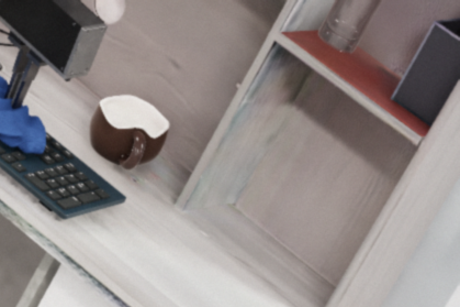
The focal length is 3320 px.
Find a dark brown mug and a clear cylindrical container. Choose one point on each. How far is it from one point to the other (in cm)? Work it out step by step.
Dark brown mug: at (111, 129), depth ≈ 436.4 cm
Clear cylindrical container: at (349, 31), depth ≈ 428.1 cm
Offset in the image plane ≈ 33.0 cm
Depth offset = 436.4 - 428.1 = 8.3 cm
Total distance = √(offset in the image plane² + depth offset²) = √(33.0² + 8.3²) = 34.0 cm
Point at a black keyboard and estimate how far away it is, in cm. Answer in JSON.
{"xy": [71, 190], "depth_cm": 418.6}
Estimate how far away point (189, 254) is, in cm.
424.6
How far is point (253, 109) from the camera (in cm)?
433.2
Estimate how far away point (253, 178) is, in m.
4.459
